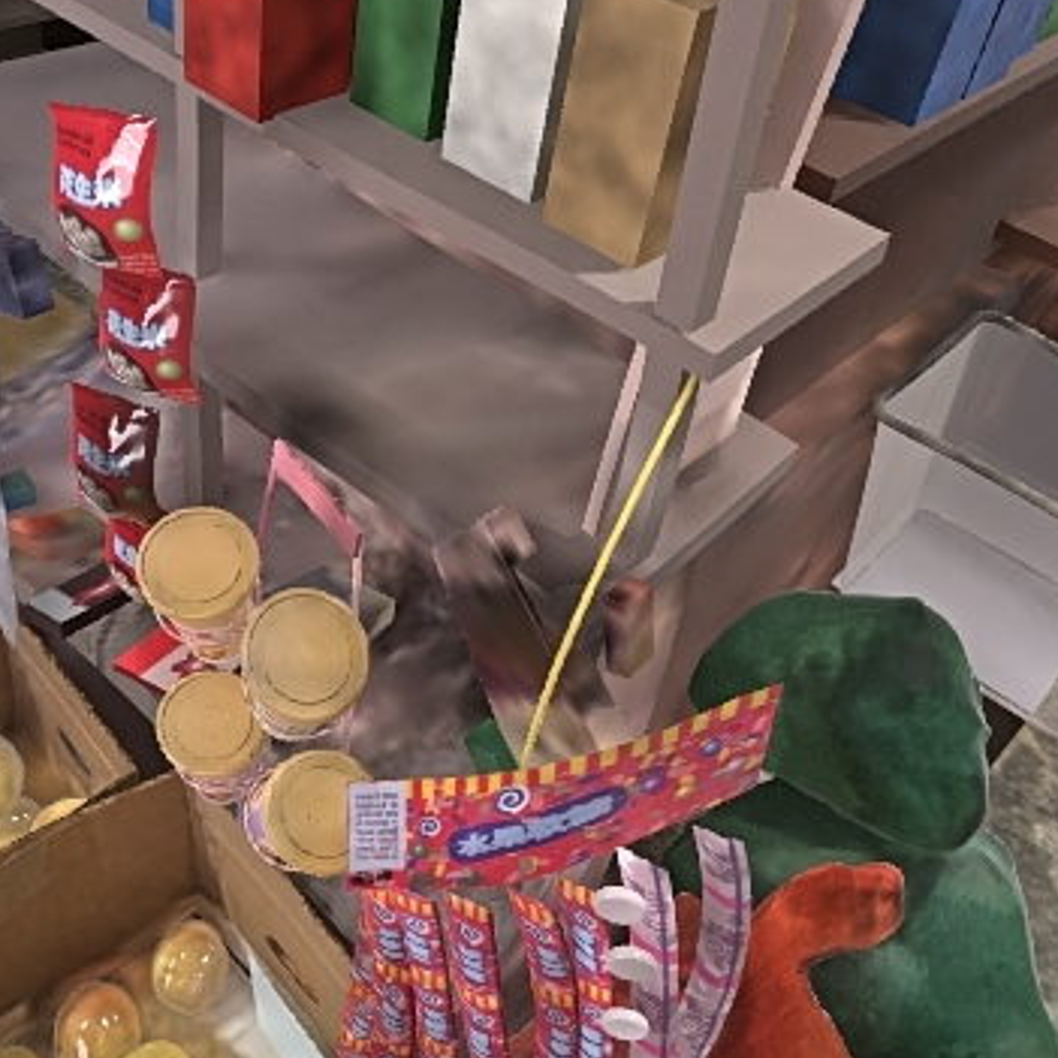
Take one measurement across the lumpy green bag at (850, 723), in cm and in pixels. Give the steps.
Actual span: about 23.8 cm
Opposite edges: (808, 795), (923, 603)
Span in the image = sqrt((923 - 808)^2 + (795 - 603)^2) = 224 px
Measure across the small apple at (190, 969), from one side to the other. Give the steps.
Actual span: about 7.3 cm
Opposite edges: (150, 969), (228, 969)
Span in the image = 228 - 150 = 78 px
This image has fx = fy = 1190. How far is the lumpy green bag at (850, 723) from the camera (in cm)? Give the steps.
Depth = focal length * actual span / span in the image = 1190 * 23.8 / 224 = 126.4 cm
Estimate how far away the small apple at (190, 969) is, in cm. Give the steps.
Depth = focal length * actual span / span in the image = 1190 * 7.3 / 78 = 111.4 cm
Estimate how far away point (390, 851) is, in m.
0.696
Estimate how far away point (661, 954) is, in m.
0.727
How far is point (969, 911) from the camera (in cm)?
118.8
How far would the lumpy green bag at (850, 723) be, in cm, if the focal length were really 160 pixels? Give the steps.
Depth = focal length * actual span / span in the image = 160 * 23.8 / 224 = 17.0 cm
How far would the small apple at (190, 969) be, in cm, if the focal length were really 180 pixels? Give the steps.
Depth = focal length * actual span / span in the image = 180 * 7.3 / 78 = 16.8 cm
